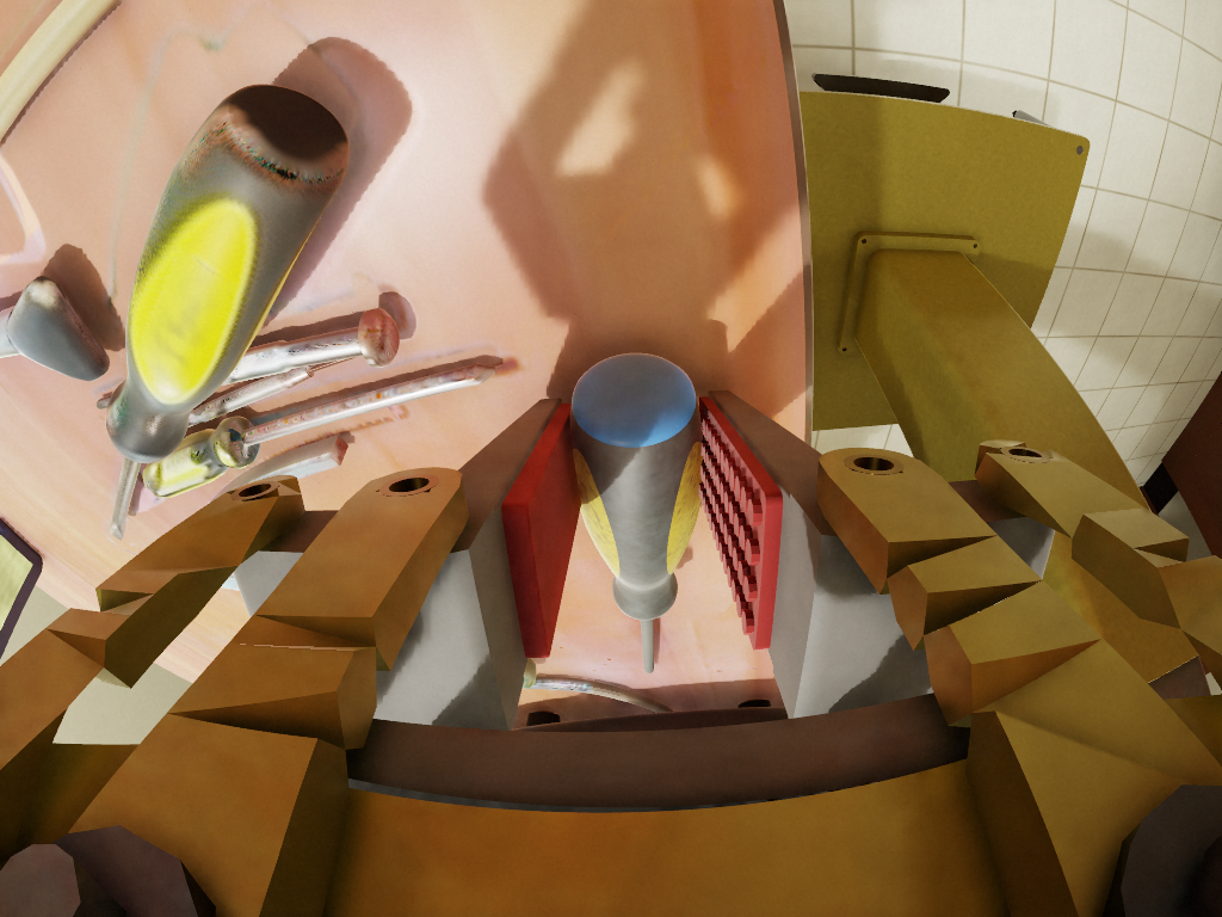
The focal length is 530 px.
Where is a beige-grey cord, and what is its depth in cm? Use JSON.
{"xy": [593, 689], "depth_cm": 26.5}
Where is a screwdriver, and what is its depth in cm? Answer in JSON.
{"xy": [640, 504], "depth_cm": 9.4}
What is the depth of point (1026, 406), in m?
0.346
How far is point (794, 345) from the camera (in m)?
0.102
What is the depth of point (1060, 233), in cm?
47.7
